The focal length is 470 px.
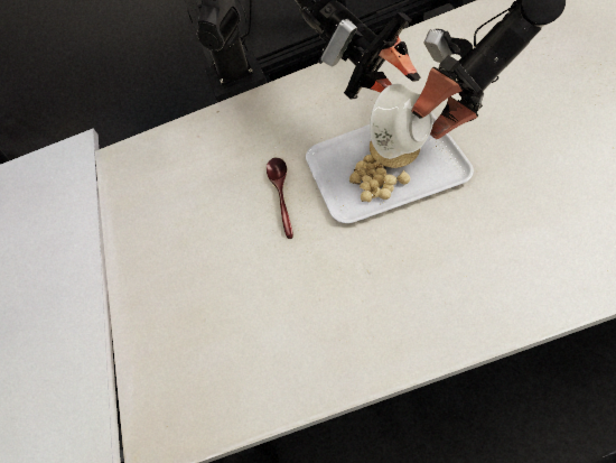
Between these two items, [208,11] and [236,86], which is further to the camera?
[236,86]

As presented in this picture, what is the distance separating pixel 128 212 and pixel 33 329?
279 millimetres

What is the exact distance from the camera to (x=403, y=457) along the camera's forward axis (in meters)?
1.37

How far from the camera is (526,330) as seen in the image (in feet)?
2.44

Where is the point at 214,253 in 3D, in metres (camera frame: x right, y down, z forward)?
(-0.178, 0.039, 0.866)

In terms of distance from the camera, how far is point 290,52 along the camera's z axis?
1145 millimetres

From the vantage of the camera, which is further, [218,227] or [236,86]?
[236,86]

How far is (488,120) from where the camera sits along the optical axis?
3.046 feet

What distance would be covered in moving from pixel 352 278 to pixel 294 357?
0.16 m

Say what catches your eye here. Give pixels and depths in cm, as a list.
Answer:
- white tray (333, 160): 92.8 cm
- white bowl (394, 123): 76.6 cm

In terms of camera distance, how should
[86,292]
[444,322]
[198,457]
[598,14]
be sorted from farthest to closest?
[598,14], [86,292], [444,322], [198,457]

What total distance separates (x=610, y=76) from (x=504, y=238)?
40.2 cm

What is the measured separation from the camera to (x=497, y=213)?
2.742 ft

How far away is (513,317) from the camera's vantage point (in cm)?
75.4

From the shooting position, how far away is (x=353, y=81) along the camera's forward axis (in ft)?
2.70

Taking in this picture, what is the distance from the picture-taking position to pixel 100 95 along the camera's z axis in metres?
2.27

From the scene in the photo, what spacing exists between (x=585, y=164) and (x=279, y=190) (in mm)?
512

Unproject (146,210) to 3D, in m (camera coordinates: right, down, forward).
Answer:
(-0.337, -0.044, 0.935)
